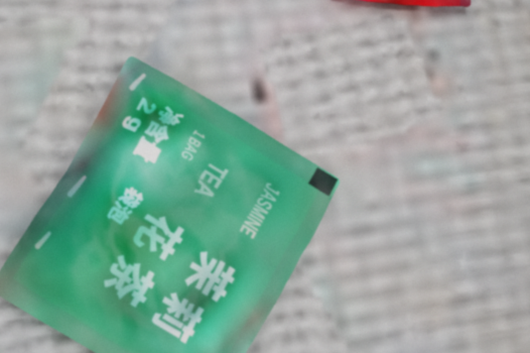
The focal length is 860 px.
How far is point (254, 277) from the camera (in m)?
0.31
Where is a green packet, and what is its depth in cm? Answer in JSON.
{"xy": [157, 237], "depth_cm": 30.1}
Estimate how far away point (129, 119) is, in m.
0.31
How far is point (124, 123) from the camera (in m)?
0.31
